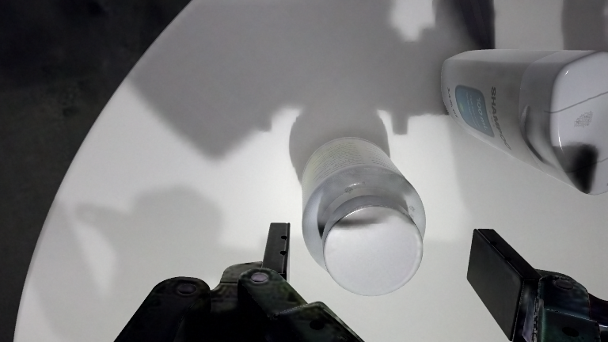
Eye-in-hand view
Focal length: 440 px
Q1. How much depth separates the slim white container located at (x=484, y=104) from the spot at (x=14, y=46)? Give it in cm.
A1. 104 cm

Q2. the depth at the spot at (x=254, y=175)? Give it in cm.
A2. 27 cm

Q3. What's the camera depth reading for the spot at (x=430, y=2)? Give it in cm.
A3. 24 cm

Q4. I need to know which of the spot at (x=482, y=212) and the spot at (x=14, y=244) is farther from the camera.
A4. The spot at (x=14, y=244)

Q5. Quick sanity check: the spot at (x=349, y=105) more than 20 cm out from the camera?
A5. Yes

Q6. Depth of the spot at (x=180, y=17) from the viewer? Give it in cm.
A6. 24 cm

